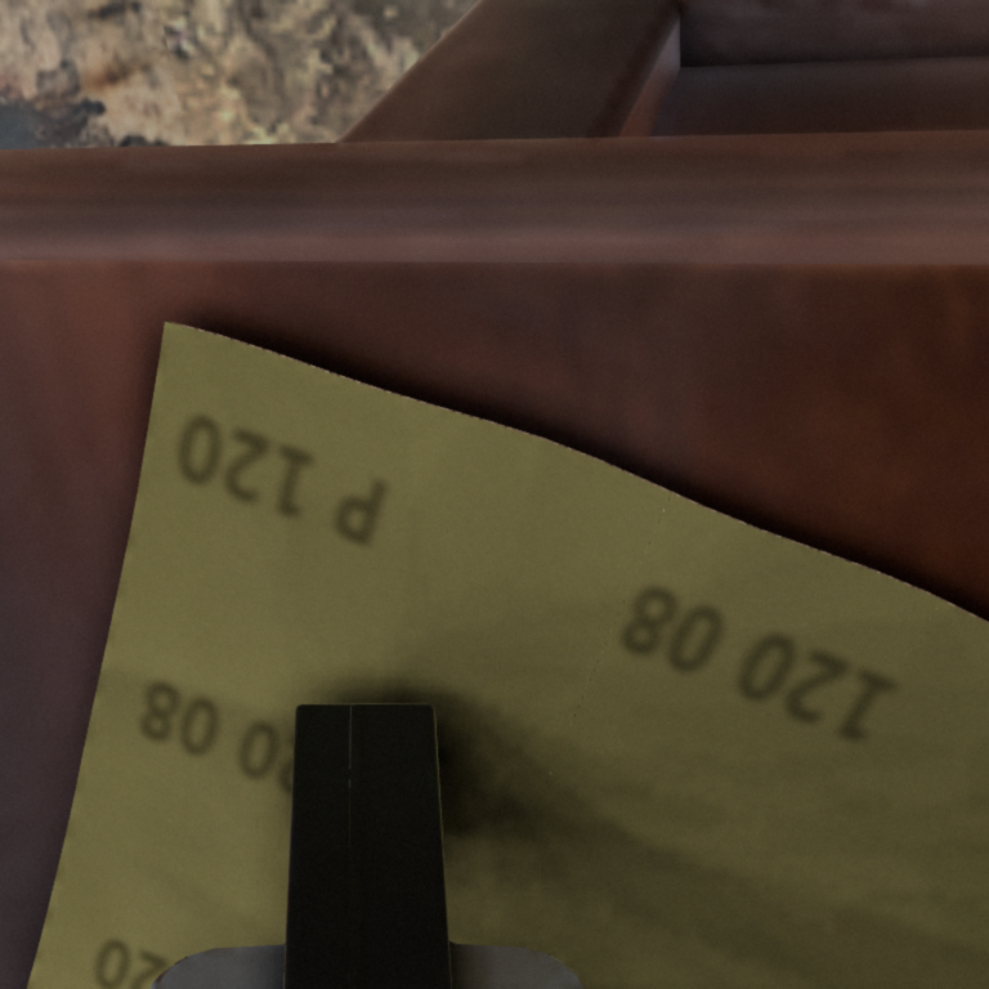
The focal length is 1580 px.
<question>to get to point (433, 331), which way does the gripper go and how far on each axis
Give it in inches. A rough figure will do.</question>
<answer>0 to the right / 2 up / 0 forward</answer>
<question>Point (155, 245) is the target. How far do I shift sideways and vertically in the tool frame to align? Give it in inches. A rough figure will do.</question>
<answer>1 to the left / 2 up</answer>
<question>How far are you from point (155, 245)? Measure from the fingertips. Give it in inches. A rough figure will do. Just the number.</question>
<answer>2</answer>
